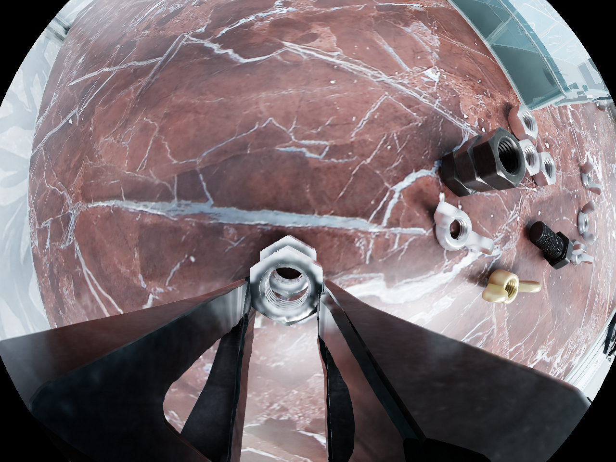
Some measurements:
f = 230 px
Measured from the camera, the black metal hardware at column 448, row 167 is 9.6cm away.
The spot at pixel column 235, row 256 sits 10.5cm from the camera.
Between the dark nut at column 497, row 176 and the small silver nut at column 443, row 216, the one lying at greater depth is the small silver nut.
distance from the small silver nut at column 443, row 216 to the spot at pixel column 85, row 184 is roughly 21.8cm
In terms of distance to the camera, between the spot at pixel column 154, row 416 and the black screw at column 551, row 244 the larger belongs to the black screw at column 551, row 244.
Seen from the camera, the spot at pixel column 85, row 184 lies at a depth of 10.4cm.
